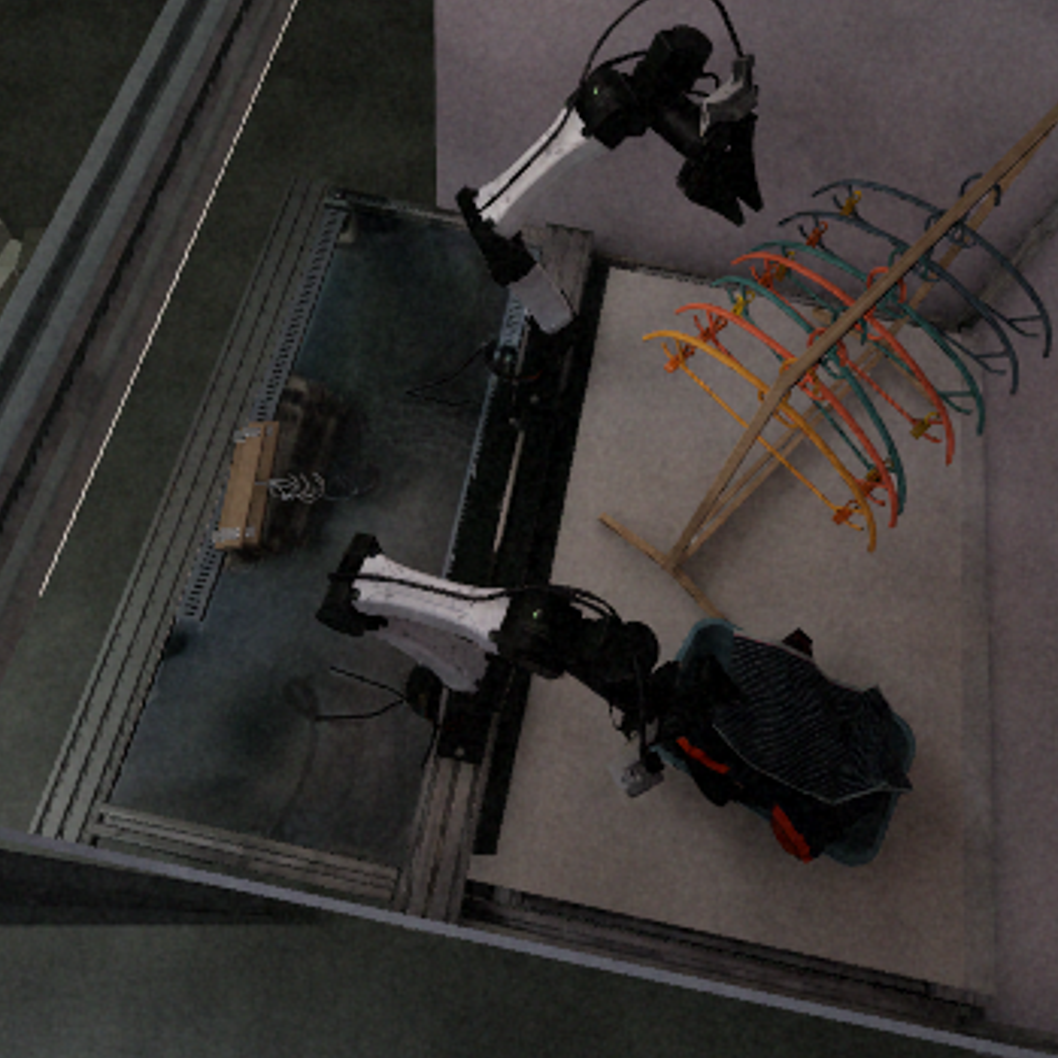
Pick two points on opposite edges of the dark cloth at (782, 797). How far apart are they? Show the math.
Physical size ~ 23.3 cm
Edges: (685, 751), (848, 829)
Apparent size = sqrt((848 - 685)**2 + (829 - 751)**2) = 181 px
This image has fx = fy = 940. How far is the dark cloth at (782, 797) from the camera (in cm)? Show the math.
Depth = focal length * physical size / apparent size = 940 * 23.3 / 181 = 121.0 cm
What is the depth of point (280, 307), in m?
1.714
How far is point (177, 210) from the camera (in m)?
0.616
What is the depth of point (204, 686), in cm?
139.9
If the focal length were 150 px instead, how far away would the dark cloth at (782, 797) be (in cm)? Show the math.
Depth = focal length * physical size / apparent size = 150 * 23.3 / 181 = 19.3 cm
